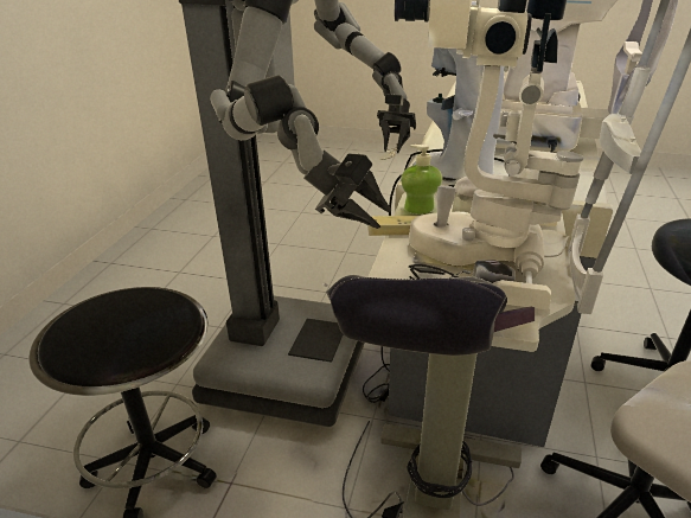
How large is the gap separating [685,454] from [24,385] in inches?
79.89

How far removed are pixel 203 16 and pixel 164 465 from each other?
125.0 centimetres

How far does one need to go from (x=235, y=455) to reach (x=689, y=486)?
1.208 m

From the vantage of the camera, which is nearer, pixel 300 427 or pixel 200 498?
pixel 200 498

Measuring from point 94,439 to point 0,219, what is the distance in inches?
38.79

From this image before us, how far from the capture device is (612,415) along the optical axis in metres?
1.759

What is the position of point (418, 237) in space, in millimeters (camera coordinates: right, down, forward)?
(144, -39, 1043)

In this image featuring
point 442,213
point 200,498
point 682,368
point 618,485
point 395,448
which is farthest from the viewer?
point 395,448

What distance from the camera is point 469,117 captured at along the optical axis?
1.296m

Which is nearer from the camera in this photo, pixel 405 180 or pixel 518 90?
pixel 405 180

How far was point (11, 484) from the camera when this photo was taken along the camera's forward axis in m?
1.596

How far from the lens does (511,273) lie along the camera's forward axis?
92.2 cm

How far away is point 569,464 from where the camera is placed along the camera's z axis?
1.505 m

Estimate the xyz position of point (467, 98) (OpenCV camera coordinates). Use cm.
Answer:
(28.9, -37.0, 128.2)

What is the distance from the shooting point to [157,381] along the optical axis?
76.84 inches

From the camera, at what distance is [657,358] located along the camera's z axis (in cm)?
199.3

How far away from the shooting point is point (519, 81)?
58.33 inches
